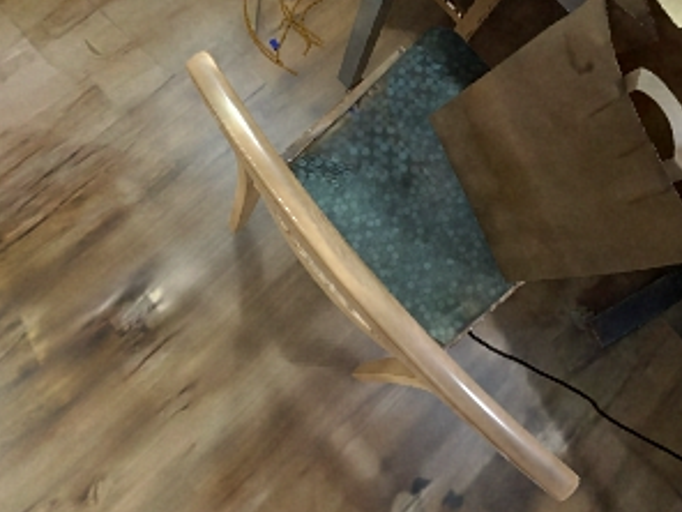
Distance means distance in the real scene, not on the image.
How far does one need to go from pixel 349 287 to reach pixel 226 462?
93.8 centimetres

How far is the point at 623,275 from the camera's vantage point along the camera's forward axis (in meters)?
1.436

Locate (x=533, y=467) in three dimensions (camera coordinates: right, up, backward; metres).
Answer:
(0.145, -0.155, -0.435)

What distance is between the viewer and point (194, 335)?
1.238 meters

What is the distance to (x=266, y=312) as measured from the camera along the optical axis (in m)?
1.270

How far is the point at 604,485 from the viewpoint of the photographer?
1361mm

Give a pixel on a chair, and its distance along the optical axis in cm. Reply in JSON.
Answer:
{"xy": [388, 231], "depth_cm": 86.4}

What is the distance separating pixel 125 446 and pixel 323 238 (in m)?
0.980

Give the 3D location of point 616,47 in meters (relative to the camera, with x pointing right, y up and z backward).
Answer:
(0.317, 0.243, -0.607)

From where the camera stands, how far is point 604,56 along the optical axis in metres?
0.548

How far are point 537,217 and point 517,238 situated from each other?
7.0cm

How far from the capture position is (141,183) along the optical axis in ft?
4.113

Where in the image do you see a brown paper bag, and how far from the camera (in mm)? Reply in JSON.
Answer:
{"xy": [544, 148], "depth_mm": 676}

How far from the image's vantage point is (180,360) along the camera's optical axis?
1227mm

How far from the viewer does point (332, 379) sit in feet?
4.198

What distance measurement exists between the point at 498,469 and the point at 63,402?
975mm
